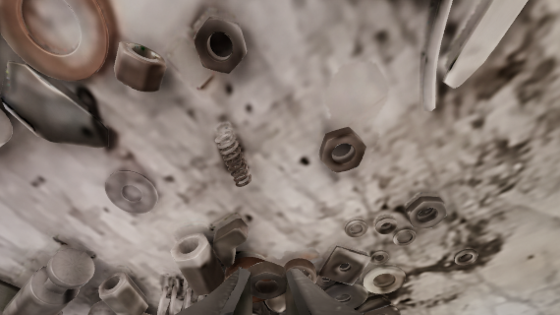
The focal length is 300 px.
Give the straight-line distance between the long nut located at (115, 291) and the tool tip.

The fingertips are 7.9 cm from the long nut located at (115, 291).

Checking alignment with the hex spacer located at (205, 275): does the arm go left or right?

I'm going with left.

Need depth of the hex spacer located at (205, 275) from the camera.

Its depth is about 12.7 cm.

The angular metal scrap located at (46, 103) — left of the gripper or not? Write 1 for yes and 0 for no.

1

How much left-right adjustment before the fingers are lined up with the copper washer located at (87, 11)?

About 4.9 cm to the left, I think.

Given the gripper's current pointing direction, how far ahead of the fingertips is the angular metal scrap located at (46, 103)?

Looks like 2.8 cm.

